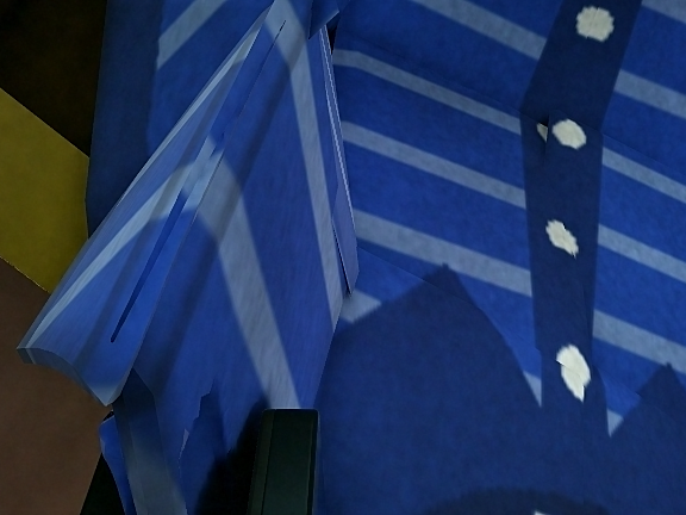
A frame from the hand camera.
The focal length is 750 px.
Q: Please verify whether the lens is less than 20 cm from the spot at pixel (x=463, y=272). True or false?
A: true
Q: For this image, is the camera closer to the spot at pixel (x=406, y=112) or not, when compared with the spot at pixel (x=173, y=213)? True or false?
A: false
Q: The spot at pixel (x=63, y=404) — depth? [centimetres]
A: about 19.2 cm
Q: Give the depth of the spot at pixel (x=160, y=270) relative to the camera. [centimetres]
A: about 6.4 cm
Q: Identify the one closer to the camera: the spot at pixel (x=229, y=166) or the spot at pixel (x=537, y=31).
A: the spot at pixel (x=229, y=166)
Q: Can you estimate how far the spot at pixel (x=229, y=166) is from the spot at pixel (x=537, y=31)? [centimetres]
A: about 15.0 cm
